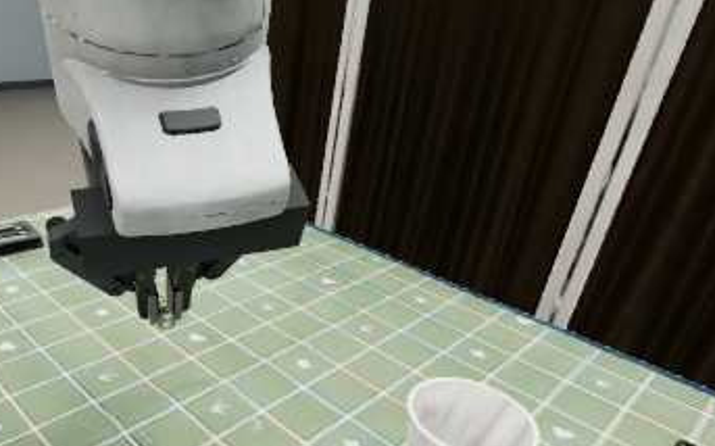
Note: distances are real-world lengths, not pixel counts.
Measured point to point, the point at <532, 401> and the point at <259, 157> are 40.1 cm apart.
The distance from the camera to the point at <121, 69> comes out to 18.9 cm.
The direct distance between the point at <440, 155> and the point at <121, 69> works out to 95.1 cm.
Along the camera's viewing axis, the point at <105, 361> is 44.8 cm out.
Going straight from the point at <48, 284> to the point at <105, 361> covers 16.4 cm.
From the camera's viewpoint, the closer of the point at <440, 155> and the point at <532, 401> is the point at <532, 401>.
Of the point at <261, 215> and the point at <48, 284>, nearest the camera position is the point at <261, 215>.
The point at <259, 157> has a depth from the camera of 19.8 cm.
